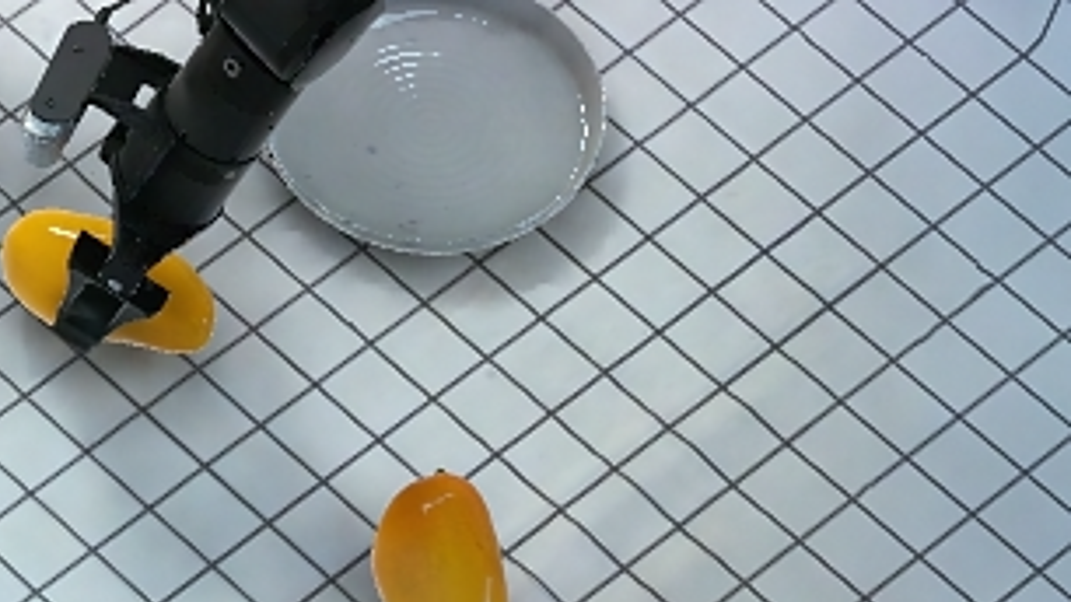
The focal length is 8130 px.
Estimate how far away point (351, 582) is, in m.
4.169
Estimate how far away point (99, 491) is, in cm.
420.0
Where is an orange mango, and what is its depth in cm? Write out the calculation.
Location: (425, 565)
Edges: (385, 601), (503, 563)
Size in pixels = sqrt((503 - 385)^2 + (601 - 563)^2) = 124 px
Actual size ≈ 6.3 cm
Depth = focal length * actual size / size in pixels = 8130 * 6.3 / 124 = 413.1 cm
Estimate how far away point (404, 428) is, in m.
4.223
